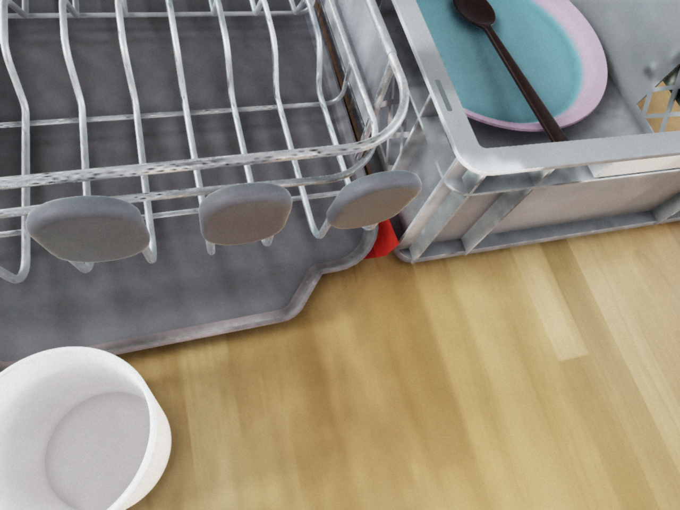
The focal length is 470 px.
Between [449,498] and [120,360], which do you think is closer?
[120,360]

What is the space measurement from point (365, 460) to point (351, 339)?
0.073 metres

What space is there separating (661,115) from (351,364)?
0.365 meters

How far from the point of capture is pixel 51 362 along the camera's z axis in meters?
0.200

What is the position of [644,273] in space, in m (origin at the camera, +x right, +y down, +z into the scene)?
(0.246, 0.015, 0.378)

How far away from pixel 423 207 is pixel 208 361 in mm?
159

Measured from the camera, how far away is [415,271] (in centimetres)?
33.8

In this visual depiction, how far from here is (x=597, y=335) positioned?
0.345m

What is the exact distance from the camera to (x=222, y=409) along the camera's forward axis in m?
0.273

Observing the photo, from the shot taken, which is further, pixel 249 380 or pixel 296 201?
pixel 296 201

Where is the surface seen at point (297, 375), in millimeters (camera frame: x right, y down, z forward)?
(-26, 75, 290)

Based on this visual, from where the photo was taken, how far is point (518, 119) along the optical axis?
410 mm

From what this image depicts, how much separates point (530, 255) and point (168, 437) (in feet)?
0.927

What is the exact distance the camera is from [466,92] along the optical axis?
41.2 centimetres

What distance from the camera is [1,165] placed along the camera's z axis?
0.284 meters

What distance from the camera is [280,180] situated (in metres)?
0.248
